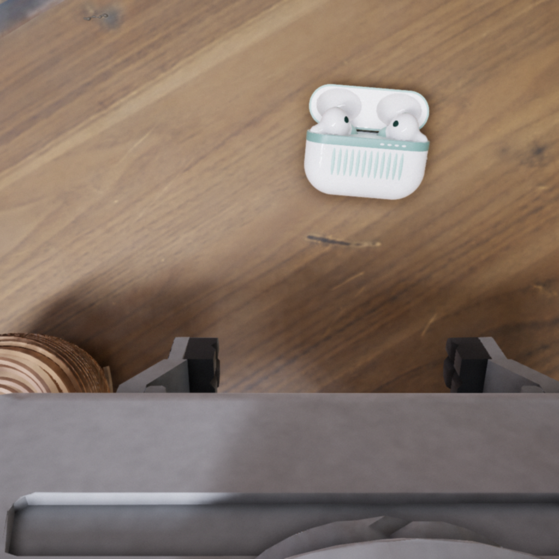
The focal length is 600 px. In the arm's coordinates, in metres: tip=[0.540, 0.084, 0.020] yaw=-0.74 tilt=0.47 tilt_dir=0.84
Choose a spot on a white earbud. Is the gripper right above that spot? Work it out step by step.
White earbud: at (405, 131)
Spot straight below the gripper: (315, 342)
Gap right in the picture ~ 0.042 m
Gap up in the picture ~ 0.101 m
Picture right, in the arm's axes = (cos(yaw), sin(yaw)) = (cos(-0.74), sin(-0.74)) = (0.738, -0.674)
Picture up, in the arm's axes = (-sin(yaw), cos(yaw)) = (0.674, 0.738)
Move = gap right * picture right + gap up * picture up = 0.042 * (0.738, -0.674) + 0.101 * (0.674, 0.738) = (0.099, 0.046) m
Goal = tip + move = (0.540, 0.084) + (0.099, 0.046) = (0.639, 0.130) m
Length of the move = sqrt(0.099**2 + 0.046**2) = 0.109 m
Lined up (within 0.02 m)? 0.109 >= 0.02, so no
